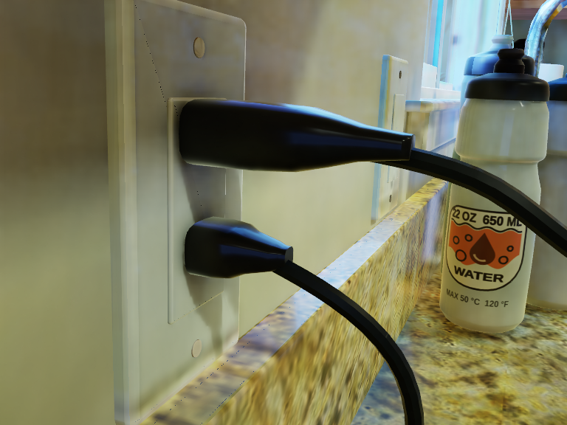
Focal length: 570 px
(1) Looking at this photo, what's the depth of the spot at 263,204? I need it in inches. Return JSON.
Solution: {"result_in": 9.5}
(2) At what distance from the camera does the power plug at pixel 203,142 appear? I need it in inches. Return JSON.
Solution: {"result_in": 6.2}
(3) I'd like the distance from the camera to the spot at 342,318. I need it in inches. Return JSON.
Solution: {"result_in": 12.0}
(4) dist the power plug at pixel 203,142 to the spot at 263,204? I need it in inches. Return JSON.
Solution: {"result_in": 3.4}
